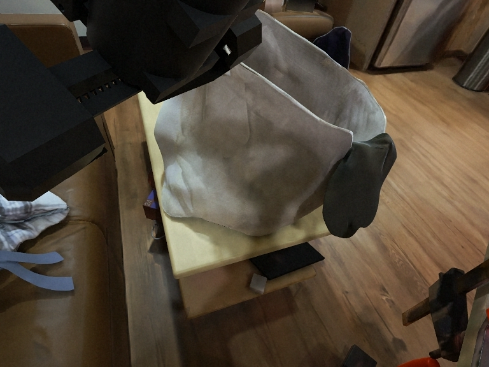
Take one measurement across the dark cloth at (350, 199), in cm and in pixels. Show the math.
True size ≈ 20.9 cm
Opposite edges: (337, 236), (374, 136)
Apparent size = √((374 - 337)² + (236 - 136)²) = 107 px
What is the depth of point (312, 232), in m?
0.73
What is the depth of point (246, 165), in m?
0.56
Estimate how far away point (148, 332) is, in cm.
93.0
